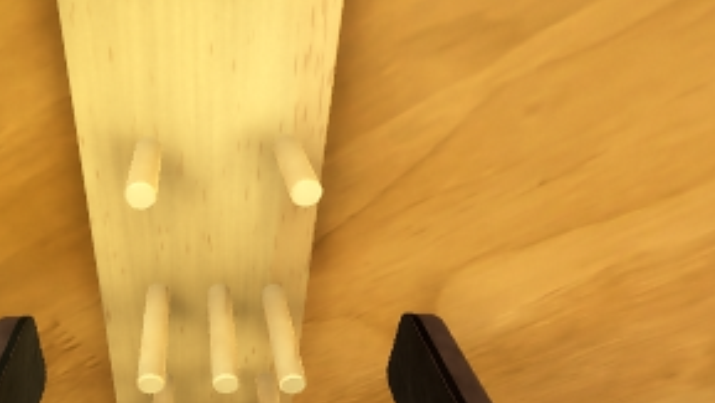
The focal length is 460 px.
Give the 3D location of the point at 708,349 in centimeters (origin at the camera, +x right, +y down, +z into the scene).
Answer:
(9.7, 4.4, 19.8)

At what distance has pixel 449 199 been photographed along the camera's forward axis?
132mm

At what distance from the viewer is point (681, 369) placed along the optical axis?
0.20m

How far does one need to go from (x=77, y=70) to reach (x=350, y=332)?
0.11m

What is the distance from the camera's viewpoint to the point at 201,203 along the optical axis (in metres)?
0.10

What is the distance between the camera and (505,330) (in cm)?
16.8

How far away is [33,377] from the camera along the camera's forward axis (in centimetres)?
8.1

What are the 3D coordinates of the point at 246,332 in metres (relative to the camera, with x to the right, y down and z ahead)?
(-0.033, 0.034, 0.123)

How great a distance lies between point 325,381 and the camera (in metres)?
0.16

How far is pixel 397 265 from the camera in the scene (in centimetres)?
14.0

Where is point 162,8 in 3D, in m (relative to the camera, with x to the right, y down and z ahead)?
(-0.036, -0.035, 0.073)

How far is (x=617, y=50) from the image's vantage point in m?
0.12

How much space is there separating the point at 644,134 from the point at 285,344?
9.9 cm

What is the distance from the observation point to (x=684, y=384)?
0.21 m
